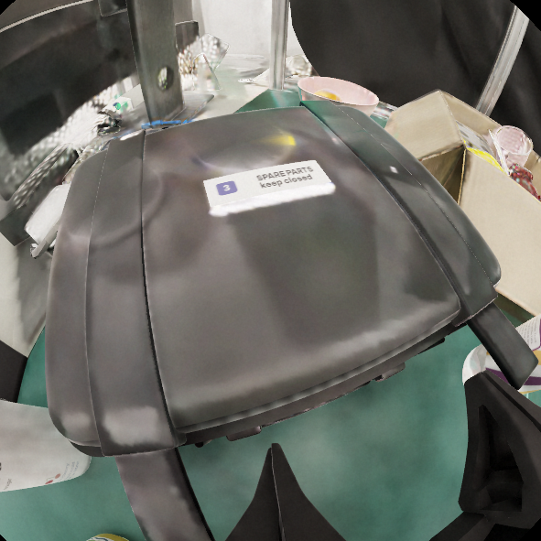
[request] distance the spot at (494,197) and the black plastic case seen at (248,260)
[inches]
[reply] 10.6 inches
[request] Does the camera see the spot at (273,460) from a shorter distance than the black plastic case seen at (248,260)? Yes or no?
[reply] yes
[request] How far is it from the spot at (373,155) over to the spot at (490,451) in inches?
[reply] 7.6 inches
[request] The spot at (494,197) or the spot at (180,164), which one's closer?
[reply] the spot at (180,164)
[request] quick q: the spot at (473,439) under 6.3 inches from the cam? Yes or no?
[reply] yes
